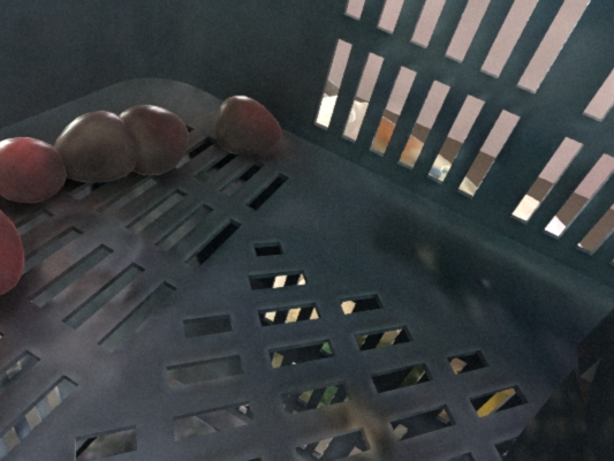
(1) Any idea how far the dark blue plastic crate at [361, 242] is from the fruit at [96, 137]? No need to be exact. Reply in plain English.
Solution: They're about 10 cm apart.
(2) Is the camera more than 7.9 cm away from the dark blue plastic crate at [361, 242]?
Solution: Yep
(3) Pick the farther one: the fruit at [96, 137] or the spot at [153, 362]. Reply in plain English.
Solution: the fruit at [96, 137]
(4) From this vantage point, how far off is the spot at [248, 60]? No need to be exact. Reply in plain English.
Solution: I'd say 21 cm.
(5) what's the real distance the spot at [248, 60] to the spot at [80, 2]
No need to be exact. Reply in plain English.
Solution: Somewhere around 7 cm.
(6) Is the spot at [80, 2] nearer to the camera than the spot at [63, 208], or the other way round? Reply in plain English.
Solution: That would be the spot at [63, 208].
